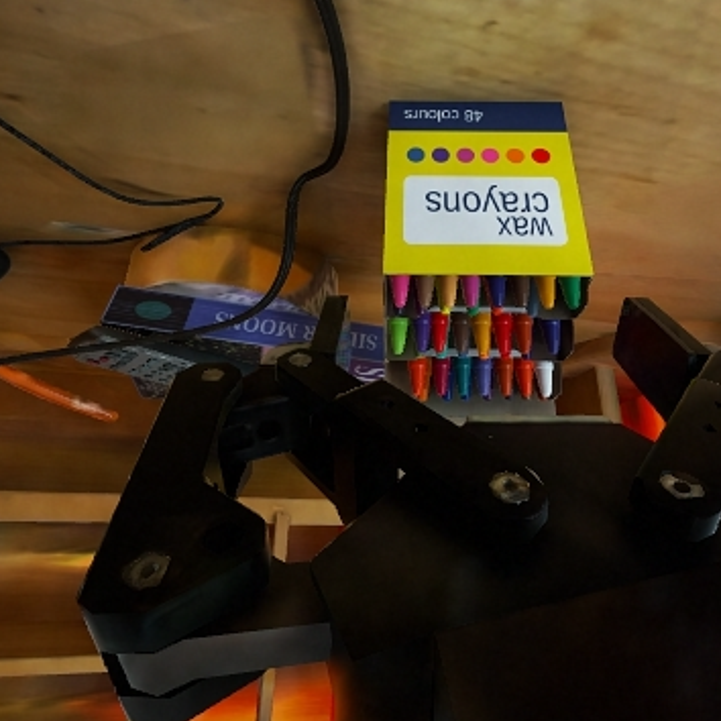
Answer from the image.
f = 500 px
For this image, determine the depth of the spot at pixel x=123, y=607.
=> 2.6 in.
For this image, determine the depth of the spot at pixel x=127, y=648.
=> 2.7 in.
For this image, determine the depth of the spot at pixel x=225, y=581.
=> 2.7 in.
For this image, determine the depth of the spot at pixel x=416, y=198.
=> 7.1 in.
